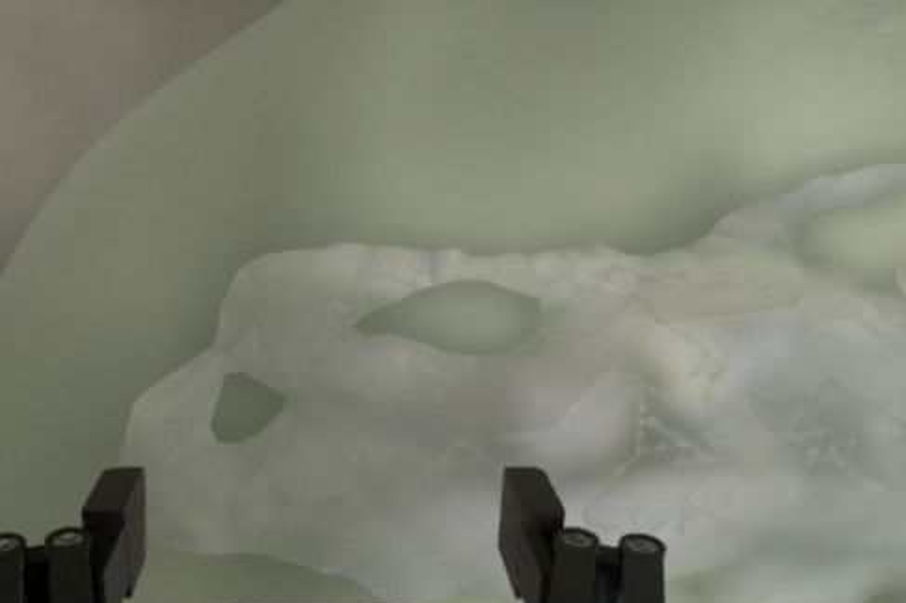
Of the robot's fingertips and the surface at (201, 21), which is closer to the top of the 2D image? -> the surface at (201, 21)
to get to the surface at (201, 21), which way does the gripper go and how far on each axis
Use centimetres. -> 2 centimeters to the left; 9 centimeters up; 3 centimeters forward
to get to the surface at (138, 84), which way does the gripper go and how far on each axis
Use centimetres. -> 4 centimeters to the left; 8 centimeters up; 2 centimeters forward
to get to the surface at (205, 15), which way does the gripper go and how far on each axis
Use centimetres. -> 2 centimeters to the left; 9 centimeters up; 3 centimeters forward
